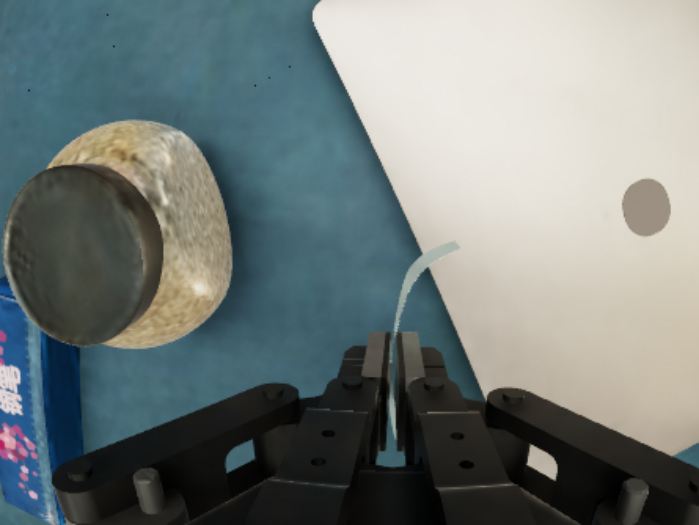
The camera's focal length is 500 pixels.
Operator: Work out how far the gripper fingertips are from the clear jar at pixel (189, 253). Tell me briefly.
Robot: 0.088 m.
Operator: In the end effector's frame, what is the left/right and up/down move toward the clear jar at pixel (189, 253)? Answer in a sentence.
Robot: Go 0.076 m left and 0.030 m up.
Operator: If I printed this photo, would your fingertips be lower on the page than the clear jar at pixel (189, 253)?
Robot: Yes.
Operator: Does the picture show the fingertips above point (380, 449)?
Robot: Yes.
